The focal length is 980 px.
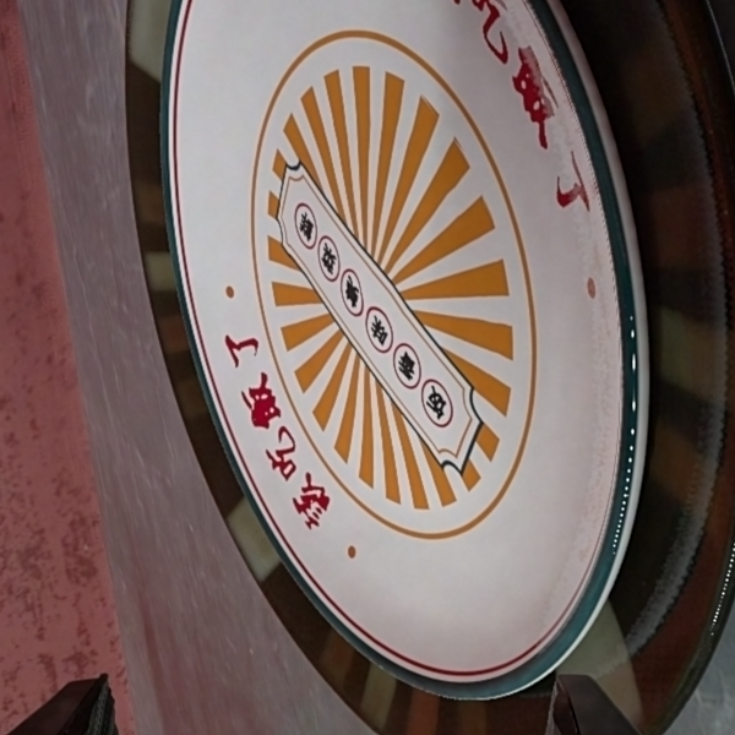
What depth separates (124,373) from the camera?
454mm

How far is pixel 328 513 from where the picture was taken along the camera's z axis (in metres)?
0.261

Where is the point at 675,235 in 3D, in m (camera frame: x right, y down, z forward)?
(0.043, -0.018, 0.136)

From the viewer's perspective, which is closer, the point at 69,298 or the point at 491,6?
the point at 491,6

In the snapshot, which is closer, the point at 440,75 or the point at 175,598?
the point at 440,75

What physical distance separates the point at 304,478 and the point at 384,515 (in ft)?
0.115

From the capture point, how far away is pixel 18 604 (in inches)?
23.19

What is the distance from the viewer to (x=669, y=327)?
0.465 feet

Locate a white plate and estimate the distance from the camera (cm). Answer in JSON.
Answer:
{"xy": [398, 328], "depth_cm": 21.6}

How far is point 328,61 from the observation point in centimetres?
21.8

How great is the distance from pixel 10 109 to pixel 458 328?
369 millimetres

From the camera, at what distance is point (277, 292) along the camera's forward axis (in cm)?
26.6

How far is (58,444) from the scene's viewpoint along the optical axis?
0.567 m

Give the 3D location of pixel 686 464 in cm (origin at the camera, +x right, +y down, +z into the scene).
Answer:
(4.7, 1.4, 14.1)

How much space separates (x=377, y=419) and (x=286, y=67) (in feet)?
0.275

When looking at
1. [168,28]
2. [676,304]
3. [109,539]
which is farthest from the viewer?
[109,539]

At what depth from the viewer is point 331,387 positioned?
0.827 feet

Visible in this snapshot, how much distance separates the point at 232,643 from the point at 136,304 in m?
0.150
